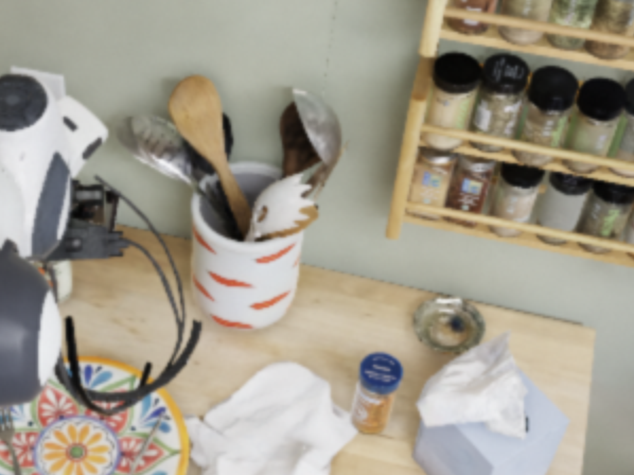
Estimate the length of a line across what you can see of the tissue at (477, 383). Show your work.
Actual size ≈ 10.4 cm
Endpoints: (428, 381), (523, 385)
Size in pixels = sqrt((523 - 428)^2 + (385 - 381)^2) = 95 px
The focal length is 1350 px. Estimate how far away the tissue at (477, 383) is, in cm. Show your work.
Depth = focal length * actual size / size in pixels = 1350 * 10.4 / 95 = 147.8 cm
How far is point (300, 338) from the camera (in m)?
1.74
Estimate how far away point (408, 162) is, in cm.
148.0
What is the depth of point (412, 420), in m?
1.66
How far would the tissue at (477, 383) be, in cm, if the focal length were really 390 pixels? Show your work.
Depth = focal length * actual size / size in pixels = 390 * 10.4 / 95 = 42.7 cm
